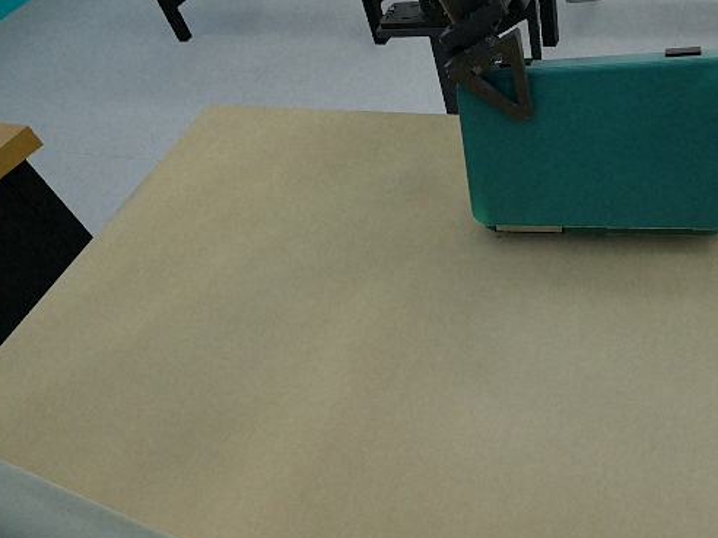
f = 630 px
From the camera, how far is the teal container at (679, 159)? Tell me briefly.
53.3 centimeters from the camera.
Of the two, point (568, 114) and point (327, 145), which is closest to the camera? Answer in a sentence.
It's point (568, 114).
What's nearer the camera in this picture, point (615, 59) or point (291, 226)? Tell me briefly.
Closer: point (615, 59)
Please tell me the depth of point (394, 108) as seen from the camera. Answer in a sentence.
It's roughly 227.0 centimeters from the lens.
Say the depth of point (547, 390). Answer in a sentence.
It's 54.3 centimeters away.
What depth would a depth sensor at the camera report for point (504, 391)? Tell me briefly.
About 55.6 centimeters from the camera.
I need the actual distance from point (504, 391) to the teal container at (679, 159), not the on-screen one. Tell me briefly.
About 25.9 centimeters.
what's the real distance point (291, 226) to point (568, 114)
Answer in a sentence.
My estimate is 37.9 centimeters.
